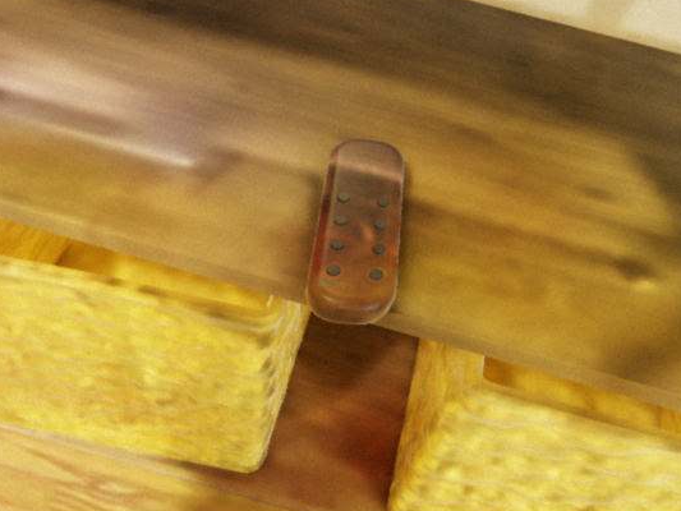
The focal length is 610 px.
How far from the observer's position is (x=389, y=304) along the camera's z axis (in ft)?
0.965

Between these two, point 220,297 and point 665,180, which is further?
point 220,297

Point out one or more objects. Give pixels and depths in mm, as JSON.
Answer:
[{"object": "remote", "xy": [367, 179], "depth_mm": 336}]

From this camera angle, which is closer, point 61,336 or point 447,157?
point 447,157

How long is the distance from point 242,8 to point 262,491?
44.2 centimetres

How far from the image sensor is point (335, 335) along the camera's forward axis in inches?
28.30

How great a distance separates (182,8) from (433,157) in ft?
0.730

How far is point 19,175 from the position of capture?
1.091 ft

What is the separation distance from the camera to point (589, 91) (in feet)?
1.481

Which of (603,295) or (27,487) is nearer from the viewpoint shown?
(603,295)

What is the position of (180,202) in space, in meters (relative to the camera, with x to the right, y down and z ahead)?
(-0.088, -0.029, 0.336)

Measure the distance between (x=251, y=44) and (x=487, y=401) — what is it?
0.291 meters

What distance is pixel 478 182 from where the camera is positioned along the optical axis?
37.7 centimetres

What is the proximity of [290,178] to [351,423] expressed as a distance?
375mm

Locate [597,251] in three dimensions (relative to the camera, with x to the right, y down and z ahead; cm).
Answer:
(15.0, -0.3, 35.4)

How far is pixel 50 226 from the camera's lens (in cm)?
32.6

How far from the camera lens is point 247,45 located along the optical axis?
0.431 m

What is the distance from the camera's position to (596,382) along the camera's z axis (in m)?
0.312
